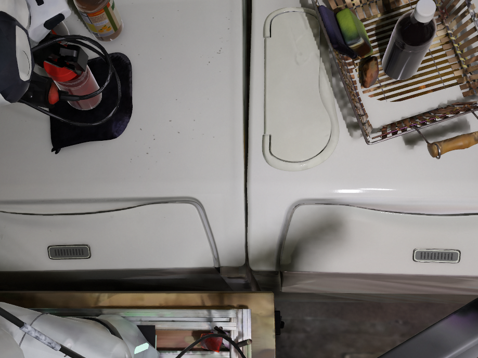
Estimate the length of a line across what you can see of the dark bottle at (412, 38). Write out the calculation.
Physical size ~ 6.6 cm
Edges: (393, 29), (429, 47)
Size in the image = sqrt((429 - 393)**2 + (47 - 29)**2) = 40 px
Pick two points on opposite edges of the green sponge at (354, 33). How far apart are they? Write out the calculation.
Physical size ~ 10.2 cm
Edges: (345, 8), (363, 58)
Size in the image = sqrt((363 - 345)**2 + (58 - 8)**2) = 53 px
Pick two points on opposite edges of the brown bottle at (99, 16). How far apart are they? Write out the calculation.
Physical size ~ 6.6 cm
Edges: (85, 23), (117, 9)
Size in the image = sqrt((117 - 85)**2 + (23 - 9)**2) = 35 px
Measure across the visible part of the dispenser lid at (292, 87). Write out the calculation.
Physical size ~ 10.1 cm
Edges: (264, 87), (318, 87)
Size in the image = 318 - 264 = 54 px
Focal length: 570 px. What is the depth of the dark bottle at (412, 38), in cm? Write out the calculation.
Depth = focal length * physical size / size in the image = 570 * 6.6 / 40 = 94.0 cm
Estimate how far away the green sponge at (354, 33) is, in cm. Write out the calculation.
Depth = focal length * physical size / size in the image = 570 * 10.2 / 53 = 109.7 cm
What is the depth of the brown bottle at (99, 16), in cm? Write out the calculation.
Depth = focal length * physical size / size in the image = 570 * 6.6 / 35 = 107.5 cm
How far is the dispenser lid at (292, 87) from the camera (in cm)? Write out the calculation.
Depth = focal length * physical size / size in the image = 570 * 10.1 / 54 = 106.6 cm
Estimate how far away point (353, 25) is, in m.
1.003
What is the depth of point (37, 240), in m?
1.119
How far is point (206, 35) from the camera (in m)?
1.132
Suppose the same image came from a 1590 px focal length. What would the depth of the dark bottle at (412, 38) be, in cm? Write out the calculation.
Depth = focal length * physical size / size in the image = 1590 * 6.6 / 40 = 262.4 cm
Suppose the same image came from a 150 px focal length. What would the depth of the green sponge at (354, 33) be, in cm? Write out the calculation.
Depth = focal length * physical size / size in the image = 150 * 10.2 / 53 = 28.9 cm
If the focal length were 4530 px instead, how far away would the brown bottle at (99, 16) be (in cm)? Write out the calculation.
Depth = focal length * physical size / size in the image = 4530 * 6.6 / 35 = 854.2 cm
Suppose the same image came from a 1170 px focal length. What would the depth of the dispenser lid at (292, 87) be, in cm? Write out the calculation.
Depth = focal length * physical size / size in the image = 1170 * 10.1 / 54 = 218.8 cm
